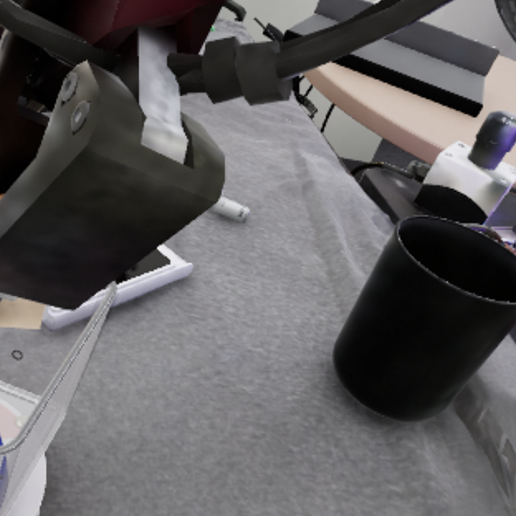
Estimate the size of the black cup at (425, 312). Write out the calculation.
True span ≈ 12.7 cm
Opposite edges: (356, 400), (487, 235)
Apparent span = √((487 - 356)² + (400 - 235)²) = 211 px
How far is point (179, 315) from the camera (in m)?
0.41
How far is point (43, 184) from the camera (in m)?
0.11
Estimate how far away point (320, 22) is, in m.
1.22
